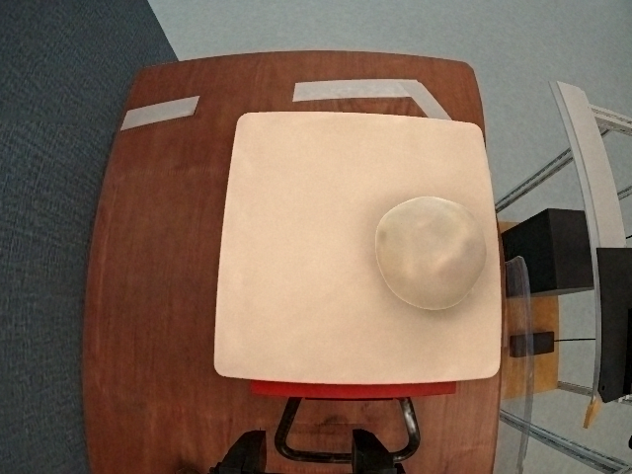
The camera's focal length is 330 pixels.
- pixel 410,344 camera range: 6.0 inches
- pixel 410,344 distance from pixel 201,115: 11.2 inches
- range to pixel 396,370: 5.9 inches
- closer one (pixel 201,115, pixel 23,316): pixel 23,316
- how much farther pixel 121,466 is than pixel 314,213: 2.1 inches
- measured depth of pixel 63,33: 7.6 inches
- distance from pixel 121,466 to pixel 63,33: 16.2 inches
